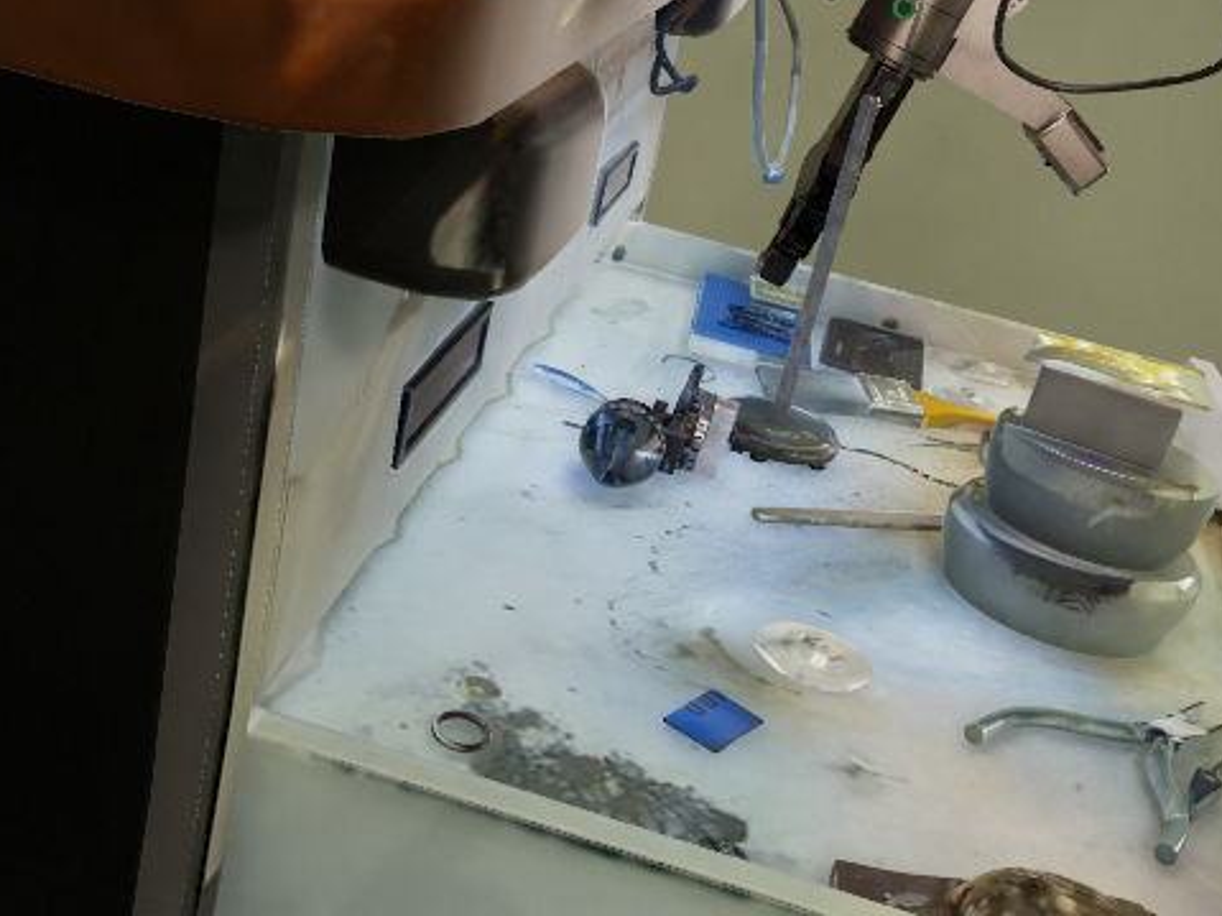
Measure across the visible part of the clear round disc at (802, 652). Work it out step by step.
True size ≈ 5.0 cm
Opposite edges: (755, 637), (871, 676)
Size in the image = sqrt((871 - 755)^2 + (676 - 637)^2) = 122 px
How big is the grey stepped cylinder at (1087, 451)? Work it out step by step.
True size ≈ 10.1 cm
Opposite edges: (992, 428), (1219, 484)
Size in the image = sqrt((1219 - 992)^2 + (484 - 428)^2) = 234 px
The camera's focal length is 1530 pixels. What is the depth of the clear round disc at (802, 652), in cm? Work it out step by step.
Depth = focal length * true size / size in the image = 1530 * 5.0 / 122 = 62.7 cm
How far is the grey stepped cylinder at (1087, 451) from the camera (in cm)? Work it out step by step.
Depth = focal length * true size / size in the image = 1530 * 10.1 / 234 = 66.0 cm
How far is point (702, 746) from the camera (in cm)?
55.2
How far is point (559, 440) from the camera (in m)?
0.79
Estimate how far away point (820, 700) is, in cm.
60.3
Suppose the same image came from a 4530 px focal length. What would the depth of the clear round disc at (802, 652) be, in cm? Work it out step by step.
Depth = focal length * true size / size in the image = 4530 * 5.0 / 122 = 185.7 cm
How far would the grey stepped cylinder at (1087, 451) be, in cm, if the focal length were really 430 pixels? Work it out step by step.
Depth = focal length * true size / size in the image = 430 * 10.1 / 234 = 18.6 cm
